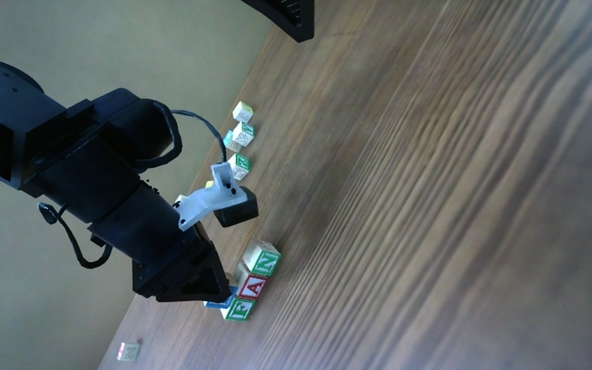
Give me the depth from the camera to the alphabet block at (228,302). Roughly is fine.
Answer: ~31 centimeters.
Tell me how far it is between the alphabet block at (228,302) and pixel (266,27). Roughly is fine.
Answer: ~66 centimeters.
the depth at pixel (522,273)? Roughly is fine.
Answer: ~16 centimeters.
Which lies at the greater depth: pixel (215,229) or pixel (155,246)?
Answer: Pixel (215,229).
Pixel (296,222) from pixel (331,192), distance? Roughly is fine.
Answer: ~6 centimeters.
